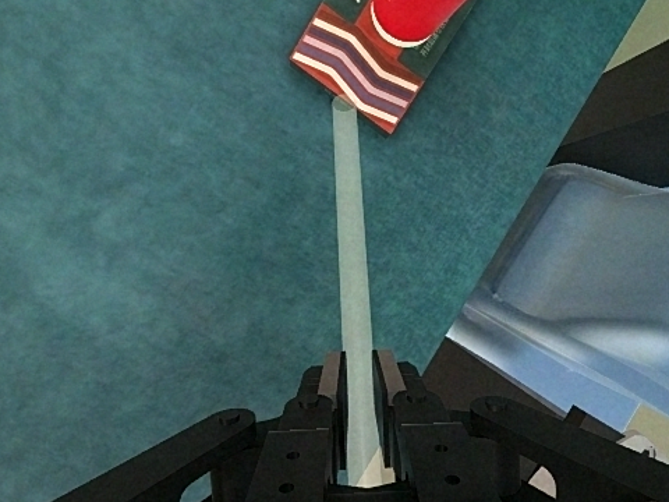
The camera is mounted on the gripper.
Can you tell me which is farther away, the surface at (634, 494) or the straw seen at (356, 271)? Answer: the straw seen at (356, 271)
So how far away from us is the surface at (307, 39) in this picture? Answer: 346 mm
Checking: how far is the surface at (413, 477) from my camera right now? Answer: 71 mm
